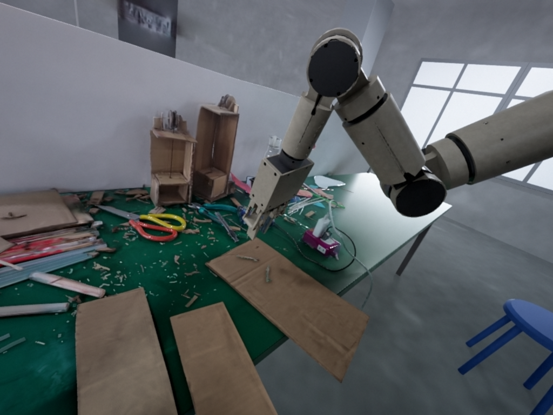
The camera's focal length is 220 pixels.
Query: Any idea how far the surface at <288, 291> is from the pinkish-white cylinder at <82, 286>? Answer in a sentence.
Result: It comes to 0.380 m.
Query: Compute the depth of the stool at <543, 332> in camera coordinates. Tell me briefly.
Result: Roughly 0.981 m.
Query: Is it the case that the large brown cardboard sheet at <315, 327> lies farther from the camera than the tall cardboard shelf model at <210, 119>? True or false?
Result: false
Query: Estimate depth: the plain brown cardboard strip at <123, 386>. Answer in a sentence.
Result: The plain brown cardboard strip at <123, 386> sits about 0.281 m away.
Query: Say how far the stool at <543, 332> is from the cardboard holder model at <166, 147>. Answer in a sentence.
Result: It comes to 1.703 m.
Query: Depth-wise, how much farther is the cardboard holder model at <166, 147> than the pinkish-white cylinder at <82, 286>? Tell me briefly.
Result: Roughly 0.287 m.
Query: Please give distance of the large brown cardboard sheet at <315, 327> from the surface at <382, 138>. Answer in a sentence.
Result: The distance is about 0.353 m.
